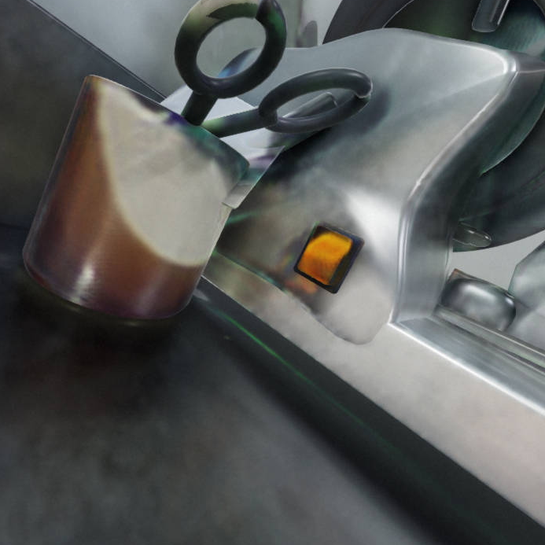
What's the as-the-crow-flies distance from the dark green scissors at 193,23 to the brown jar at 101,242 in centimeters?
7.8 centimeters
What's the as-the-crow-flies distance from the spot at 536,255 to the spot at 511,221 in centimeters?
3.7 centimeters
What's the as-the-crow-flies distance from the spot at 394,211 to the spot at 507,513 in centimeters?
13.5 centimeters
What's the as-the-crow-flies distance from the spot at 171,270 to the spot at 526,211 in centimeters?
28.1 centimeters
what depth is the brown jar at 101,242 at
In centimeters, please.
11.5 centimeters
As seen in the photo, which lies farther from the camera: the dark green scissors at 193,23 or the spot at 526,211?
the spot at 526,211
What's the extra depth of the spot at 511,221 beyond the spot at 394,211 in centimeters?
12.1 centimeters
